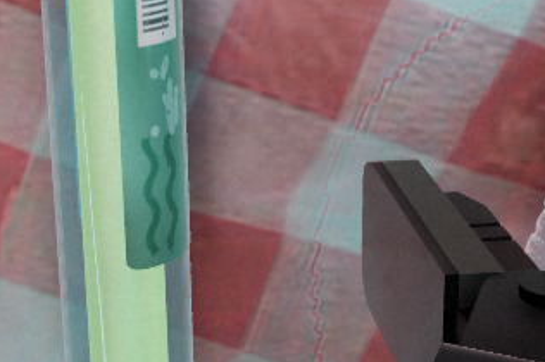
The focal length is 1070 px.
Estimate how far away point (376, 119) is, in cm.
24.4
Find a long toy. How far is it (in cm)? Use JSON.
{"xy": [104, 171], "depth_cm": 21.4}
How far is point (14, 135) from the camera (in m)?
0.243
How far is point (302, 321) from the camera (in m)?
0.256
